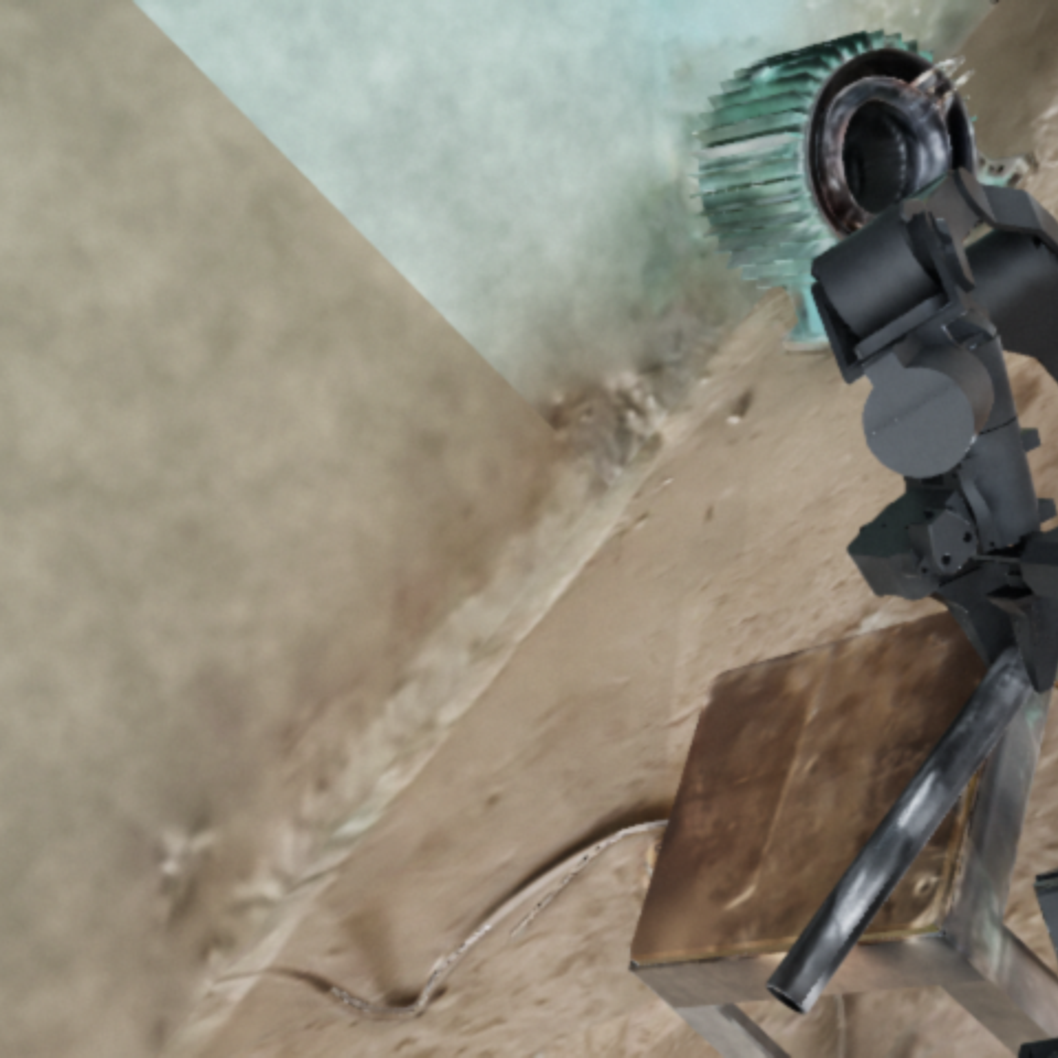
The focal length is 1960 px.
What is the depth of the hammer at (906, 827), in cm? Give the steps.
True size ≈ 23.4 cm
Edge pixels: (782, 1003), (1023, 663)
Apparent size = √((1023 − 782)² + (1003 − 663)²) = 417 px
Distance = focal length × true size / apparent size = 1960 × 23.4 / 417 = 110.0 cm
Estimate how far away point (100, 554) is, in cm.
215.6
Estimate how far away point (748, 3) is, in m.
2.467
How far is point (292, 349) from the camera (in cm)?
223.6
